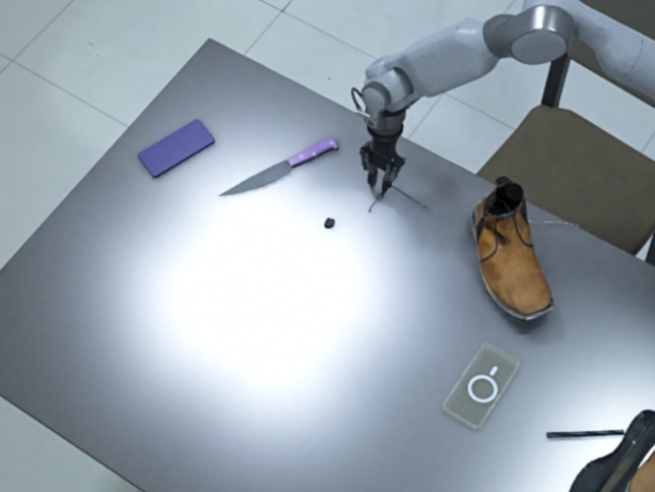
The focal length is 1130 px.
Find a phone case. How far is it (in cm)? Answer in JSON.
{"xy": [487, 361], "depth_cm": 215.3}
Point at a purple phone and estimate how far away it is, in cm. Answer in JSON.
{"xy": [187, 144], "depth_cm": 240.6}
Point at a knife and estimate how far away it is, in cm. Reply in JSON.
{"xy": [322, 148], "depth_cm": 238.7}
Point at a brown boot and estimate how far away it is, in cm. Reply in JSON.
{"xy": [500, 266], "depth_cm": 217.2}
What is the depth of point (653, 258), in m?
3.00
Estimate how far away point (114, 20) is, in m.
3.59
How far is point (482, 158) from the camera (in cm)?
329.1
